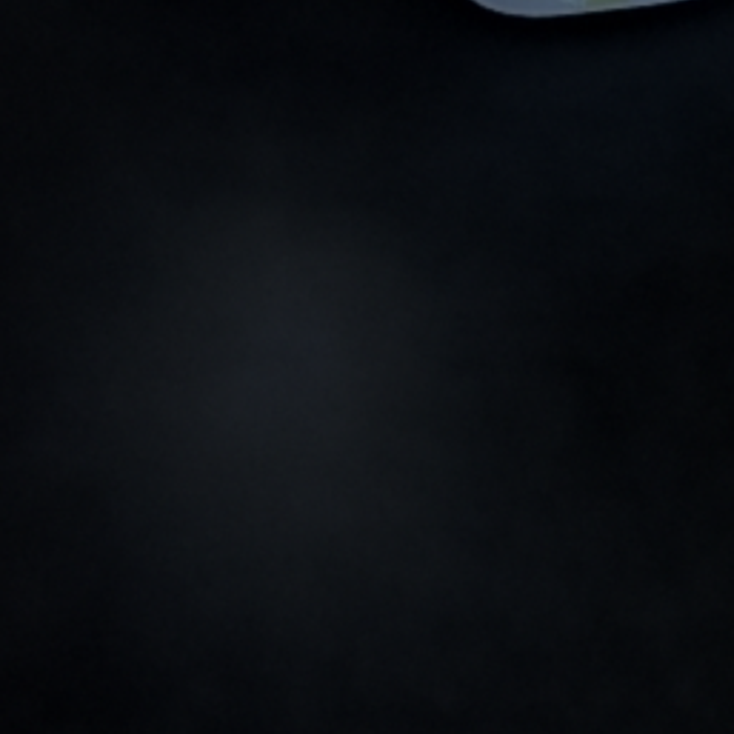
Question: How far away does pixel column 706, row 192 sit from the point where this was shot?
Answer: 210mm

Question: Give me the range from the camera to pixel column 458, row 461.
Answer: 182mm

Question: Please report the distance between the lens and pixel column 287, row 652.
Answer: 168mm

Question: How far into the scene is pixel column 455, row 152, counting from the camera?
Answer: 219mm

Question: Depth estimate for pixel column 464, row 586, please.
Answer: 172mm

